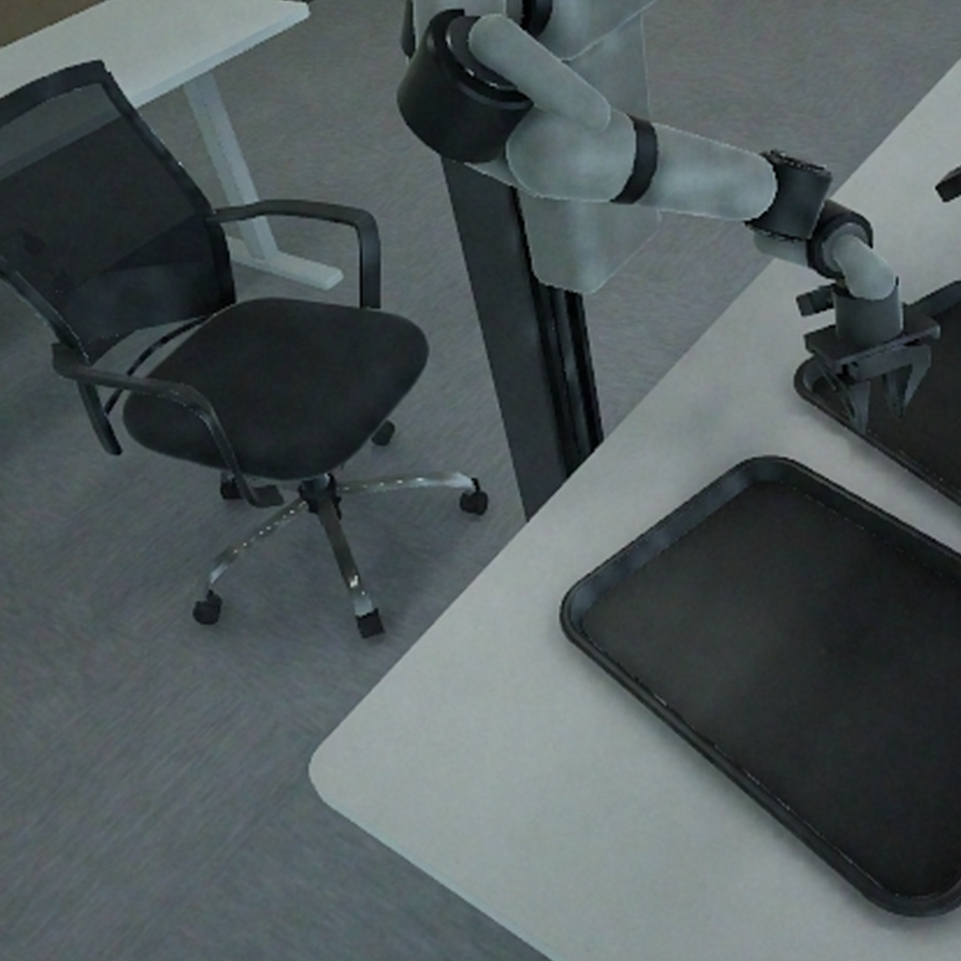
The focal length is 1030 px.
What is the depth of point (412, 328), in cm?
189.4
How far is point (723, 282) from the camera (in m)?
2.65
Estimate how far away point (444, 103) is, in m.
0.69
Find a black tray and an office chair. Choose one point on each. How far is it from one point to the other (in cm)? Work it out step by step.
Black tray: pixel (848, 674), depth ≈ 86.8 cm
Office chair: pixel (119, 207), depth ≈ 185.4 cm
Difference across the image ≈ 120.6 cm
Depth difference = 185.4 - 86.8 = 98.6 cm
Distance = √(difference across the image² + depth difference²) = √(120.6² + 98.6²) = 155.8 cm
